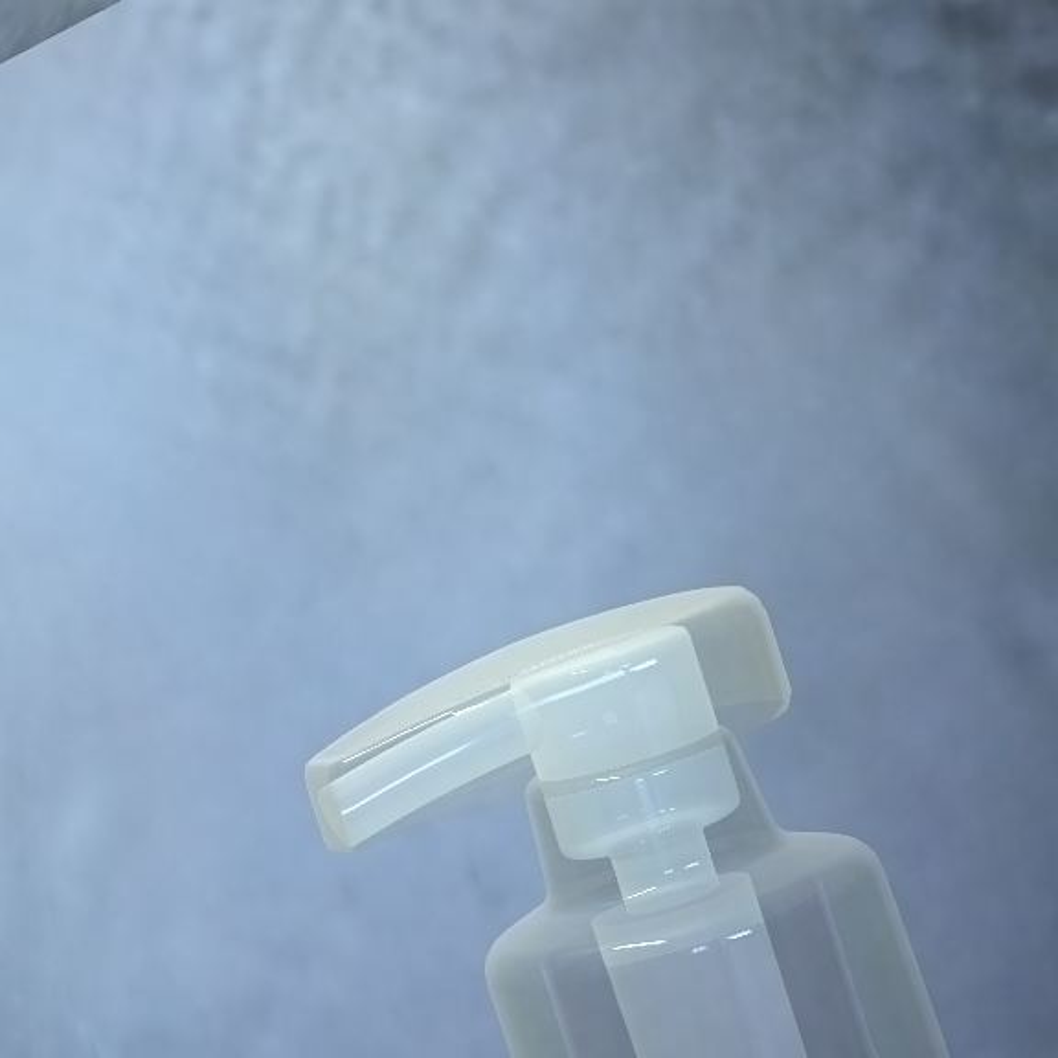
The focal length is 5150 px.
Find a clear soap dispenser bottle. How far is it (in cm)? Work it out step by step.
Location: (483, 750)
Edge pixels: (310, 796), (775, 641)
Span in pixels = √((775 − 310)² + (796 − 641)²) = 490 px
Actual span ≈ 3.8 cm
Distance = focal length × actual span / span in pixels = 5150 × 3.8 / 490 = 39.9 cm
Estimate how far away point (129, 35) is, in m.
0.698
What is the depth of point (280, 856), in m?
0.696
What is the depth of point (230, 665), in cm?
69.6
